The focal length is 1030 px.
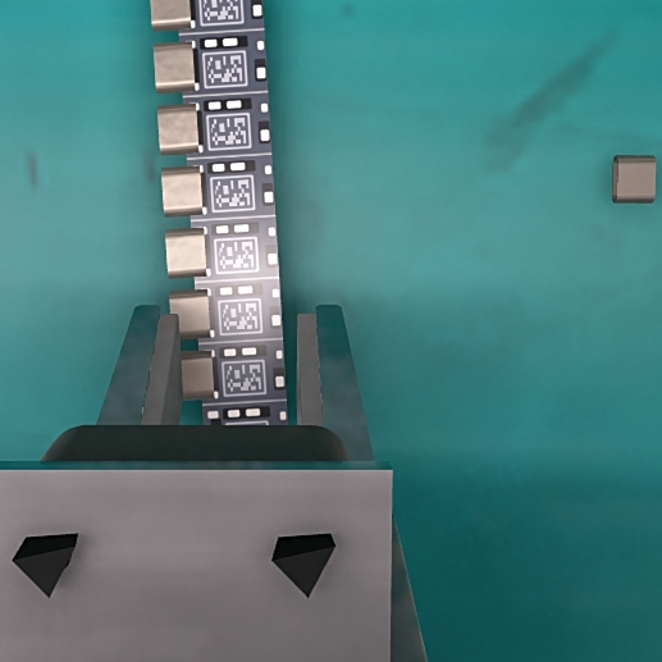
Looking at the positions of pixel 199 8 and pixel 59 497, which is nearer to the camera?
pixel 59 497

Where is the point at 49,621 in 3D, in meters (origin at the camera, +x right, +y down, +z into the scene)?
(-0.018, 0.019, 0.066)

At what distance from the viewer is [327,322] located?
169mm

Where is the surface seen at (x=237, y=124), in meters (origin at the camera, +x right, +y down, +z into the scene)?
(-0.016, -0.036, 0.178)

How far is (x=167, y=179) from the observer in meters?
0.177

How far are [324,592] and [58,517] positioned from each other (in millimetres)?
18

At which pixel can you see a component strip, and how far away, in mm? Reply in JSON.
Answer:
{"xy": [226, 8], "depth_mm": 176}

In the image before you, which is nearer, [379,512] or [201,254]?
[379,512]

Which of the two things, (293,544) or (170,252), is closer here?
(293,544)

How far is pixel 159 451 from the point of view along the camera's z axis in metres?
0.074

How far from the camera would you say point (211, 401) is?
182mm

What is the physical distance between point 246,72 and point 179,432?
0.111m

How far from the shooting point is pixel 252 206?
18.0 centimetres

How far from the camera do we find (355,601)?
6.7 cm

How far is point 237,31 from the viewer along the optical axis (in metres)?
0.177

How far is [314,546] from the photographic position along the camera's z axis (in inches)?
2.53
